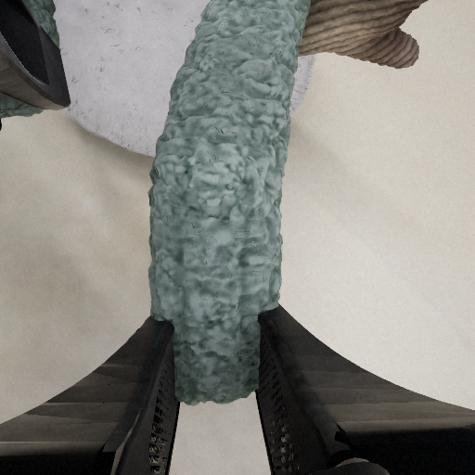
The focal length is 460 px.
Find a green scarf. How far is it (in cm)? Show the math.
Pixel: (215, 169)
Edge pixels: (147, 192), (280, 206)
Span in pixels = √((280 - 147)² + (206 - 192)²) = 134 px
True span ≈ 3.1 cm
Depth = focal length · true span / span in pixels = 460 · 3.1 / 134 = 10.6 cm
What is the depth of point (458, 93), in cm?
27.8
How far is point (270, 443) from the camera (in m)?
0.10
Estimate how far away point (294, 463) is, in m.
0.07
